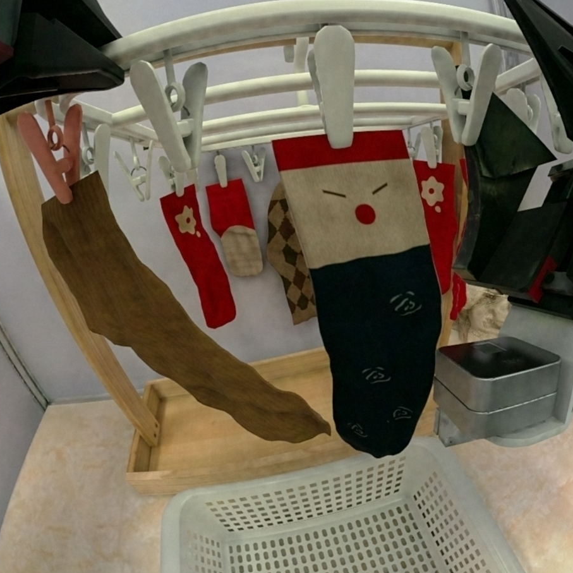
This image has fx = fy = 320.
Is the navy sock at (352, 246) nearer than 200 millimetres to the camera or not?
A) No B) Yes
B
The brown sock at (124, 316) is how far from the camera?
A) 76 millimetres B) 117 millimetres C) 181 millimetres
C
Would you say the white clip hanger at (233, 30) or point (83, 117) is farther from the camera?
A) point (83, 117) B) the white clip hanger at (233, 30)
A
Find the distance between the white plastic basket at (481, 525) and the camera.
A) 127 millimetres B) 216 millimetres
B
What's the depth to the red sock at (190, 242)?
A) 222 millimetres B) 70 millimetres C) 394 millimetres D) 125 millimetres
C
